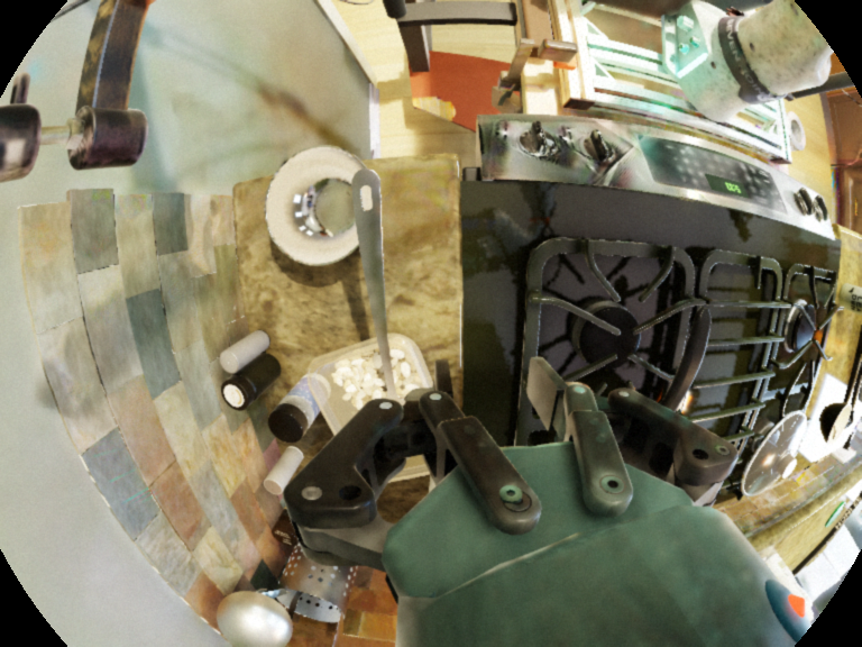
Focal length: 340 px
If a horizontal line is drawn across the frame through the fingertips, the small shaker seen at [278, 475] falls below it.
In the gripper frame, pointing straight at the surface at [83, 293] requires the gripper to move up.
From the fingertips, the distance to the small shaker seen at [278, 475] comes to 385 mm.
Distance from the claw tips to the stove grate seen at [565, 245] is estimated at 220 mm.
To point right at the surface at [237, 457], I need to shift 279 mm to the left and 195 mm down.
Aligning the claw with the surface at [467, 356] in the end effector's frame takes 17 mm to the right and 79 mm down.
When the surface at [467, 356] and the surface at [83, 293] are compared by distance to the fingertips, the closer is the surface at [467, 356].
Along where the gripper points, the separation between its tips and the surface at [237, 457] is 144 mm.
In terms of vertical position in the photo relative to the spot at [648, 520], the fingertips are further up.
